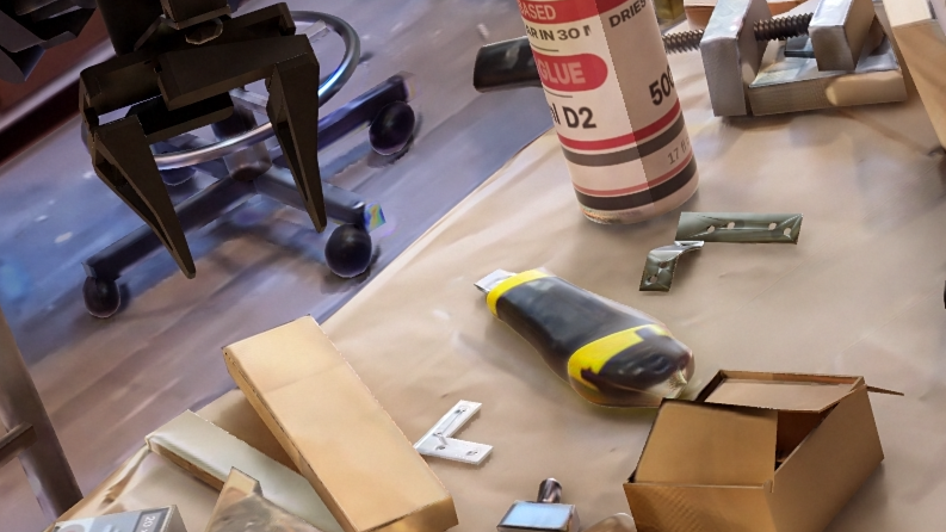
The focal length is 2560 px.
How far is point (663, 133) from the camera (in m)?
1.239
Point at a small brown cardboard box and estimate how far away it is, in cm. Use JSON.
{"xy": [697, 489], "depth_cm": 97.5}
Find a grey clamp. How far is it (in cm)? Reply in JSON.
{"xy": [854, 59], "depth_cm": 129.1}
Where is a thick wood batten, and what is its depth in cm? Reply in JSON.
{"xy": [376, 476], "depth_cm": 109.0}
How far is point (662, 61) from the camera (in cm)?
123.5
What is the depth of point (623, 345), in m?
1.114
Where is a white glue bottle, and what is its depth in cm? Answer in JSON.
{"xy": [561, 11], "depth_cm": 120.6}
